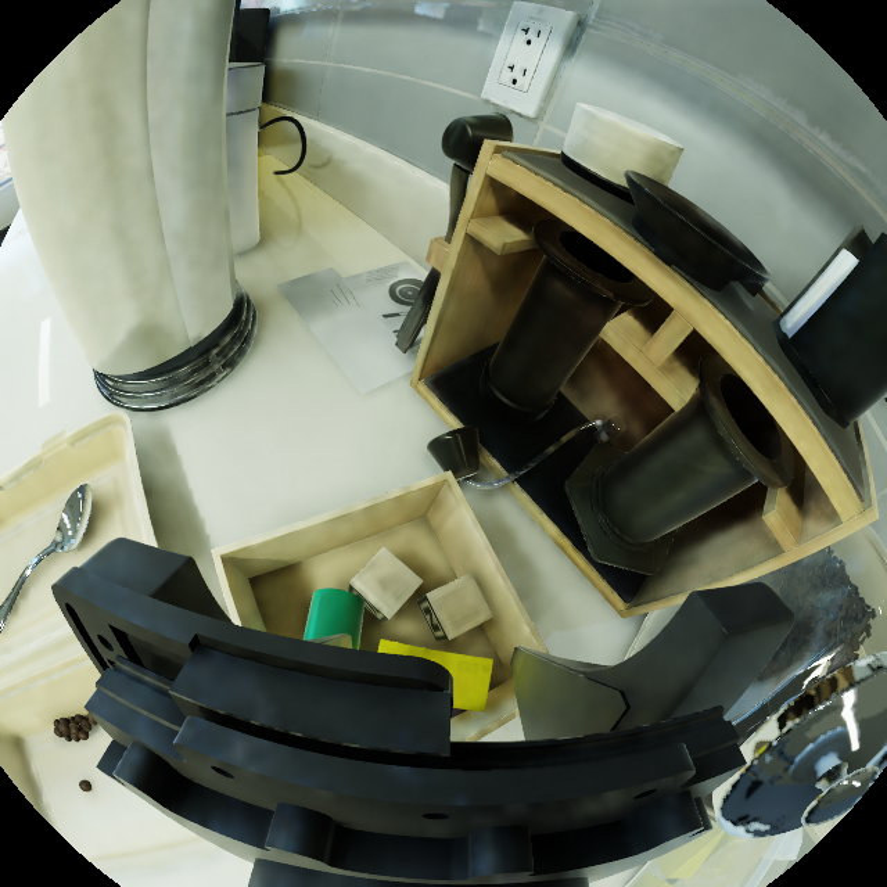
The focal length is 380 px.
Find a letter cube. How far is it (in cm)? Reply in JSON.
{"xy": [380, 584], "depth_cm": 18.9}
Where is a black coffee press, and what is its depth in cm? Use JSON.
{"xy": [707, 442], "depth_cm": 15.8}
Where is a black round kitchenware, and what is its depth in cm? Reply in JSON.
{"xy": [714, 259], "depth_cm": 10.3}
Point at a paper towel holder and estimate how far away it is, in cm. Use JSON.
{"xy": [211, 347], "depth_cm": 24.8}
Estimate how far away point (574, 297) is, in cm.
18.9
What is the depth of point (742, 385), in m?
0.172
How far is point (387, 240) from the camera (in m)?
0.424
